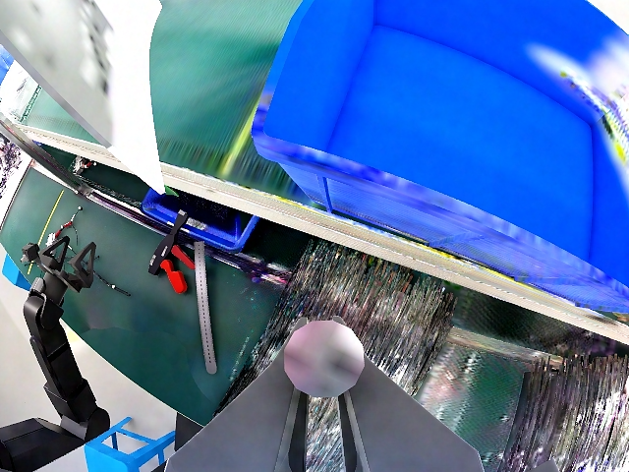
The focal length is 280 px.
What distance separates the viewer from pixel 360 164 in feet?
0.48

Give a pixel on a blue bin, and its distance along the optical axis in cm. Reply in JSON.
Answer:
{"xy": [213, 226], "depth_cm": 71.0}

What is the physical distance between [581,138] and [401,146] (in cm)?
31.5

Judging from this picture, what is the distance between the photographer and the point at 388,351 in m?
0.54

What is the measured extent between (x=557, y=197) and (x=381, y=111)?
25.6 centimetres

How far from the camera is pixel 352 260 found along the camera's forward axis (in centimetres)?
62.5

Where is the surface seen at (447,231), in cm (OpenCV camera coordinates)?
(9.9, -0.3, 19.0)

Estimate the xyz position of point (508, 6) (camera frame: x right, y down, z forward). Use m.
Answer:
(0.244, -0.288, 0.199)

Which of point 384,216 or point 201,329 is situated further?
point 201,329

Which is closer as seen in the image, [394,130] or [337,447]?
[394,130]

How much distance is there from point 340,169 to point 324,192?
54 mm

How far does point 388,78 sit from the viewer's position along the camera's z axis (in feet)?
0.98

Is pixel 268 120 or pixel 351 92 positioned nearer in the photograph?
pixel 268 120

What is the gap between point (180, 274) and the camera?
2.120 ft

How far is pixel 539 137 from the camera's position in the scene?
270 mm

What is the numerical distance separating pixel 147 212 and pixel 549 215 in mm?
877

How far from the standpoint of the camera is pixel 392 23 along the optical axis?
30.1 cm

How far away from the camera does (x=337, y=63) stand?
23.5cm
